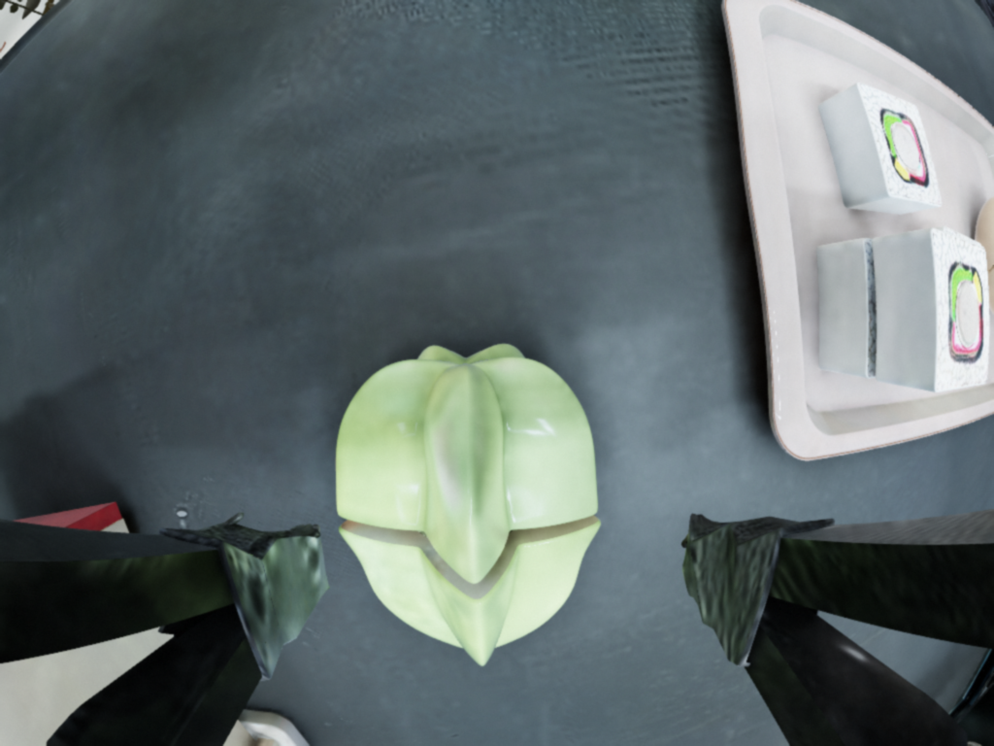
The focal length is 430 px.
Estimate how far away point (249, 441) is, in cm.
10.3
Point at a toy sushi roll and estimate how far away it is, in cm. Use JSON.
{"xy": [931, 279], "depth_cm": 5.8}
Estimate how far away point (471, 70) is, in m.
0.09
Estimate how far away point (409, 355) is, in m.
0.10
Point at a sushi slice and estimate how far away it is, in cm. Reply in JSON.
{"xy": [890, 139], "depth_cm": 7.5}
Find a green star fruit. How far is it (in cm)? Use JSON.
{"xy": [453, 418], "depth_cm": 6.1}
